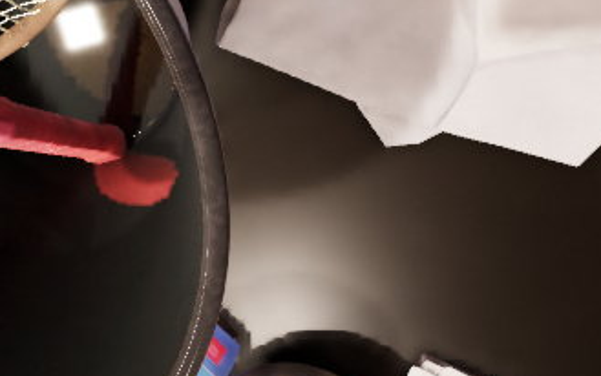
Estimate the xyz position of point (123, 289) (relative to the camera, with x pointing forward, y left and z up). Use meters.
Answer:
(0.303, 0.087, -0.049)

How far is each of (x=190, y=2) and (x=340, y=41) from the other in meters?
0.11

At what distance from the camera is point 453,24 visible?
1.293 feet

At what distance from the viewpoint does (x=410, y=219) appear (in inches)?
19.19

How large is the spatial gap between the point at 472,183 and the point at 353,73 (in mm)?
124

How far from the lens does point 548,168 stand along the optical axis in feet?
1.55

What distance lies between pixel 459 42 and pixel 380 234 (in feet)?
0.52

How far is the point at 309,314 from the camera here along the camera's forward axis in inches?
20.47

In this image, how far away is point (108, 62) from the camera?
0.43m

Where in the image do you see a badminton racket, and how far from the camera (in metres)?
[15,130], 0.300 metres

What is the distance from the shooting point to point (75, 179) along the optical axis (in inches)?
16.94

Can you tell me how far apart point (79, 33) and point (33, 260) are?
166 millimetres

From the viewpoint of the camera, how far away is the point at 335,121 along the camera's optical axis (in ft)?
1.50

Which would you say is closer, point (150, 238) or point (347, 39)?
point (150, 238)

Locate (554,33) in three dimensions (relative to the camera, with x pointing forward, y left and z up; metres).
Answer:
(0.382, -0.143, 0.091)

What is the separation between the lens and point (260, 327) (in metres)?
0.53
